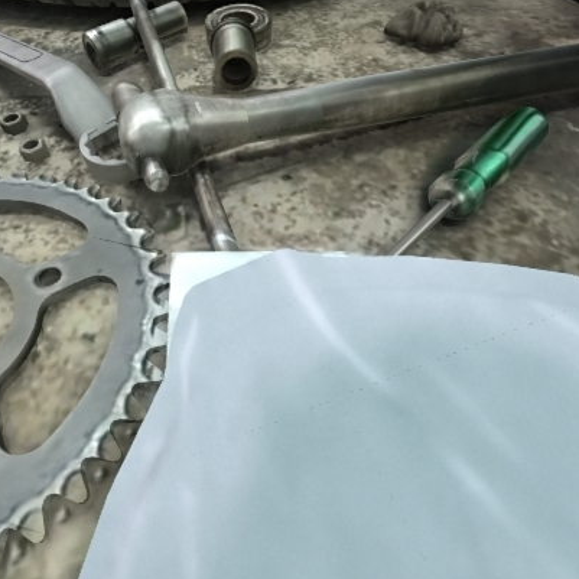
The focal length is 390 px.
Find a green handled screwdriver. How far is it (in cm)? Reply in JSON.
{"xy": [468, 181], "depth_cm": 18.4}
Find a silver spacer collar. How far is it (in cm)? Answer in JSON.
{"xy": [234, 62], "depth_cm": 28.0}
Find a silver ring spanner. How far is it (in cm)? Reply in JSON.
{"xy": [93, 107], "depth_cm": 23.1}
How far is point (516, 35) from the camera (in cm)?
29.8
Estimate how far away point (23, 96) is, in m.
0.285
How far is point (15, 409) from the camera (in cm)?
15.7
